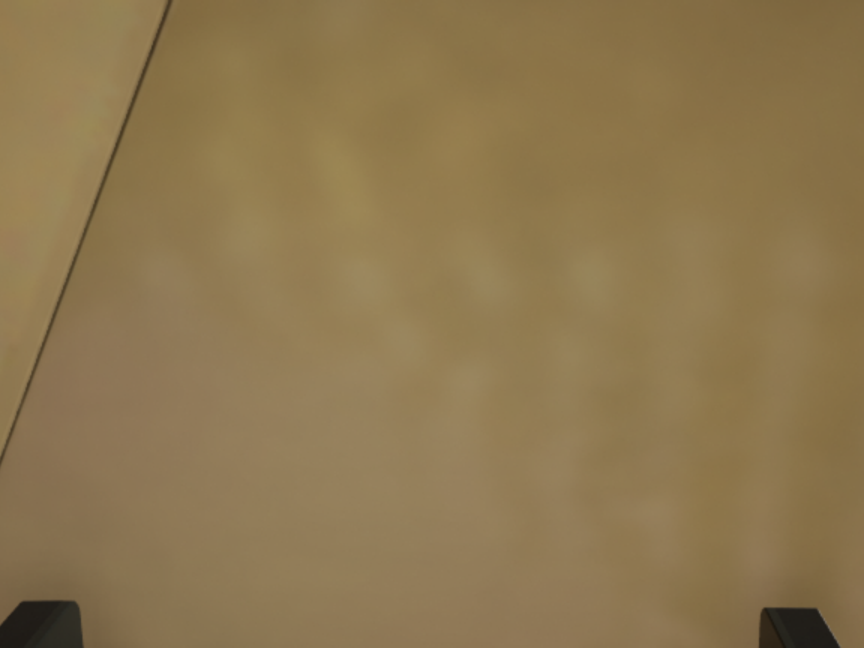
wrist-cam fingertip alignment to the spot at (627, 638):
Right: 29 mm, then down: 5 mm.
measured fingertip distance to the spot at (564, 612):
20 mm.
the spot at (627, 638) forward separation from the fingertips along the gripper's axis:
7 mm.
